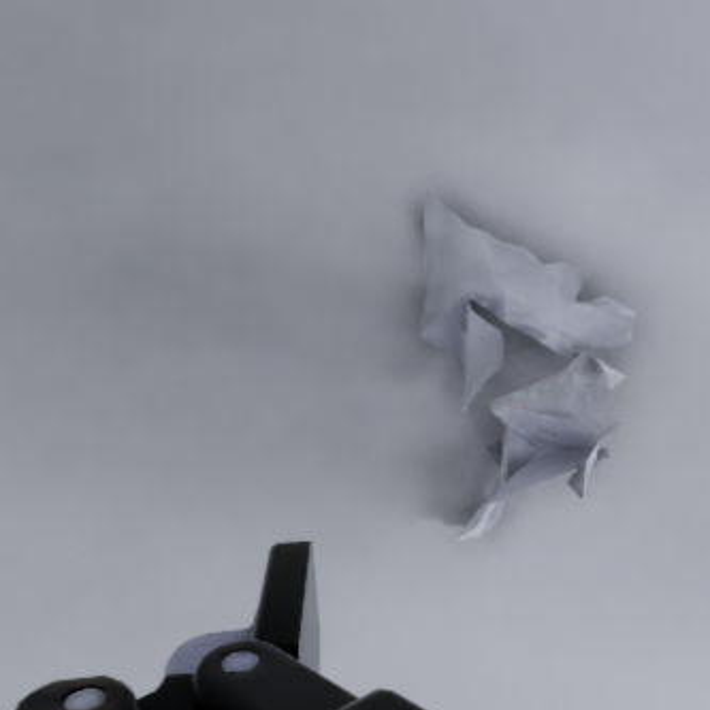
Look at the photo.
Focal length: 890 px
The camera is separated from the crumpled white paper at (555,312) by 10.3 in.
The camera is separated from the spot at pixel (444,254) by 10.8 in.
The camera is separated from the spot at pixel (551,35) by 10.5 in.
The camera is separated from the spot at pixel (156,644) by 12.2 in.
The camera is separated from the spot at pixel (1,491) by 11.8 in.
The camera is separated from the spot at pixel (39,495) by 11.8 in.
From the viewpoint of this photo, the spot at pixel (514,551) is 11.7 in away.
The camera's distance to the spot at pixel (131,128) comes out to 10.9 in.
